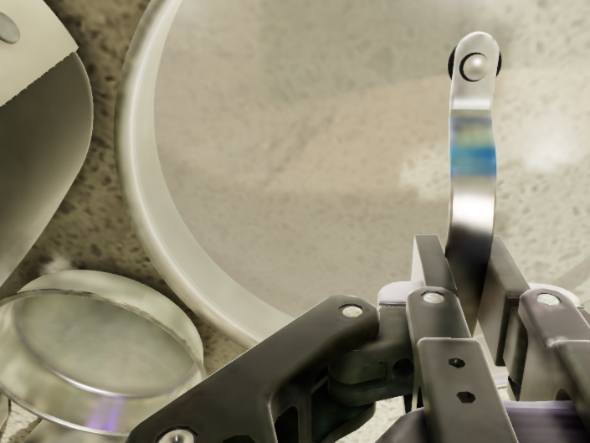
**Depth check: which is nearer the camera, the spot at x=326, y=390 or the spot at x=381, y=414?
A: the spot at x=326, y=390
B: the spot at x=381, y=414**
A

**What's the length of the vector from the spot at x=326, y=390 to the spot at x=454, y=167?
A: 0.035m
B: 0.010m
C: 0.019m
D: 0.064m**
D

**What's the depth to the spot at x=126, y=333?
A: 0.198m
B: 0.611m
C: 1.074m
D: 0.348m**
D

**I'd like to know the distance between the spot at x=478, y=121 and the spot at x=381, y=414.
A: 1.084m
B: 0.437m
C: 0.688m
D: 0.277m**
D

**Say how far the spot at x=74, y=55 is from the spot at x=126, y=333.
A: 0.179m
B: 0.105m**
A

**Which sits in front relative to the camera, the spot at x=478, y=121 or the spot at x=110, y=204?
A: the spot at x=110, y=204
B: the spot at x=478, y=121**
B

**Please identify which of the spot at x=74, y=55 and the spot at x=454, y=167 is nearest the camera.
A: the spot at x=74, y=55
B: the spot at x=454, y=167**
B

